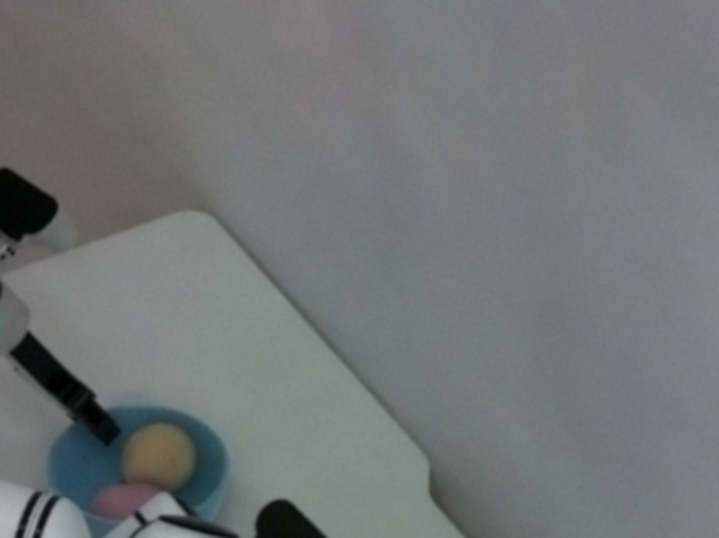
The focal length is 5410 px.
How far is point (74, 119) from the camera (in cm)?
502.2
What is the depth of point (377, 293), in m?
4.535
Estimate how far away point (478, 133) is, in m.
4.251
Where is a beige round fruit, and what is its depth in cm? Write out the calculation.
Position in the image: (163, 446)
Opposite edges: (123, 449), (195, 464)
Size in pixels = √((195 - 123)² + (464 - 449)²) = 74 px
Physical size ≈ 6.1 cm
Distance from the camera = focal length × physical size / size in pixels = 5410 × 6.1 / 74 = 446.0 cm
